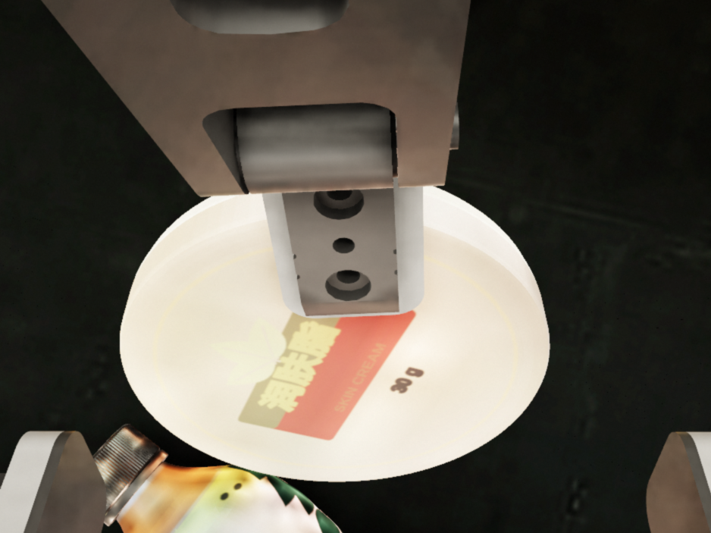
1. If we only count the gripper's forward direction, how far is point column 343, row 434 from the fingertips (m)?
0.021
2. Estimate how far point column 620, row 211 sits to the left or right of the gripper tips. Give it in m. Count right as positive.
+0.093
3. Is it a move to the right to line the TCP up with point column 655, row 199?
Yes.
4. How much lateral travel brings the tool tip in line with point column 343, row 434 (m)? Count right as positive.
-0.007
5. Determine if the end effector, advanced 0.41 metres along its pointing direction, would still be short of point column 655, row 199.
No.
